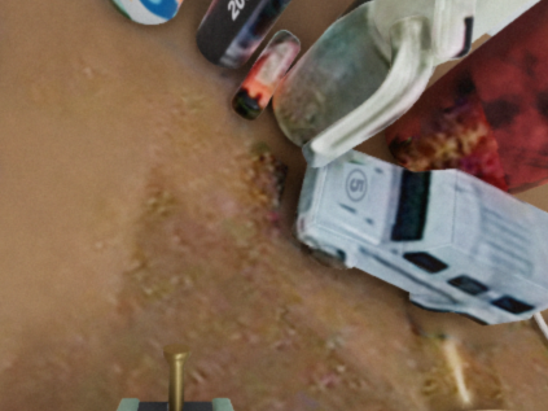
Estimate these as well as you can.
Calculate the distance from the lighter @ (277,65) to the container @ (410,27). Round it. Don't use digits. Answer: Fourteen centimetres.
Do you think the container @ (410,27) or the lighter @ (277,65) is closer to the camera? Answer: The container.
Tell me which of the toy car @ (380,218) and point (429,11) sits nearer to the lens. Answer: Point (429,11).
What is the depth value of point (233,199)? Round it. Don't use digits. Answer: Thirty-three centimetres.
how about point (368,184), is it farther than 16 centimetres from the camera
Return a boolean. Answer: True
